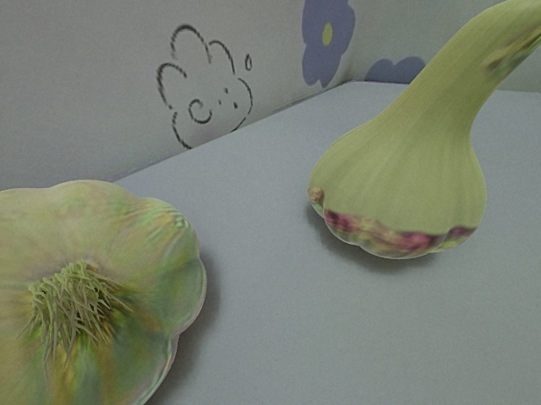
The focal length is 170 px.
Query: Estimate depth: point (459, 231).
A. 20 cm
B. 5 cm
C. 8 cm
D. 13 cm
Result: B.
Query: What's the camera's distance to the pale yellow garlic bulb at (430, 173)?
A. 9 cm
B. 3 cm
C. 5 cm
Result: C.
Query: Estimate the distance that separates the pale yellow garlic bulb at (430, 173) and point (194, 294).
A. 7 cm
B. 12 cm
Result: A.
Query: Quick one: depth of point (528, 14)?
A. 3 cm
B. 2 cm
C. 6 cm
Result: A.
